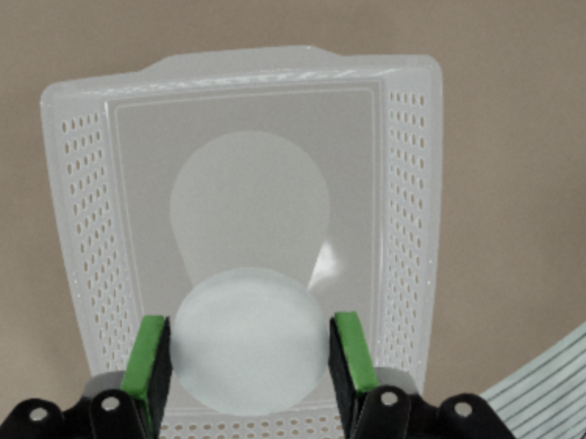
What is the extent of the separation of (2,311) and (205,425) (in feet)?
0.647

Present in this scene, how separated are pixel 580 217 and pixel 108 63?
15.14 inches

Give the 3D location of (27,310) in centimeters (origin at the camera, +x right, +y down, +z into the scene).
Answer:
(-21.0, 7.5, 33.0)

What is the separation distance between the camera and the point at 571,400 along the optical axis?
59.9cm

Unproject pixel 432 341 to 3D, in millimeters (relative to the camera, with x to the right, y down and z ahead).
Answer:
(115, 100, 369)

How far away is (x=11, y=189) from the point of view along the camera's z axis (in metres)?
0.300

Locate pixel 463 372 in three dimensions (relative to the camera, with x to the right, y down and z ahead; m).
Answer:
(0.151, 0.134, 0.383)

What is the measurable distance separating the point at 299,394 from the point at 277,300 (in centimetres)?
3.7

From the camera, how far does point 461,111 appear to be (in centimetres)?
31.4

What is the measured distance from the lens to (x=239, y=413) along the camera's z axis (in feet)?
0.502

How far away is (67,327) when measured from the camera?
337 millimetres

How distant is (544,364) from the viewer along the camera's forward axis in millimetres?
571

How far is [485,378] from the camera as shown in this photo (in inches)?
15.31

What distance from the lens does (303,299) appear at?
0.145 meters

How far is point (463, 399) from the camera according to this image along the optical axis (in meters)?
0.112

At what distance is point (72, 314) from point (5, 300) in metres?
0.060
